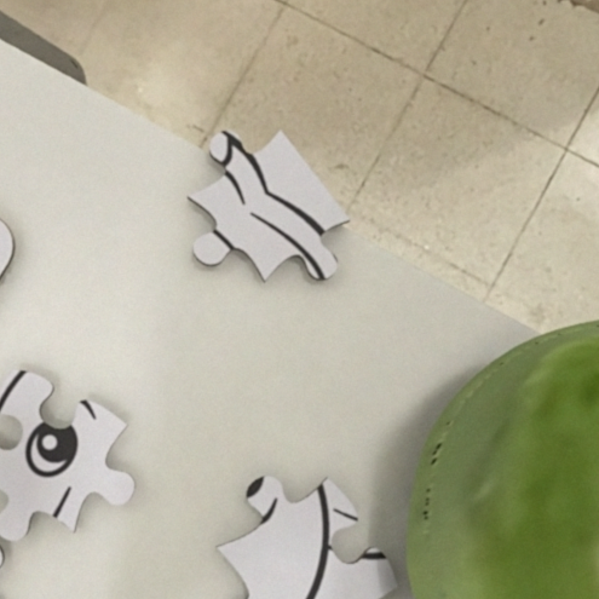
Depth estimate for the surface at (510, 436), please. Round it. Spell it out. four inches
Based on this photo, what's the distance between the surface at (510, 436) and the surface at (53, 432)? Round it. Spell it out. four inches
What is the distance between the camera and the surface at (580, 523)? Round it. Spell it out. four inches
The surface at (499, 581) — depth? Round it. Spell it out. four inches
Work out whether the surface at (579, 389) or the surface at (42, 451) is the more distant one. the surface at (42, 451)
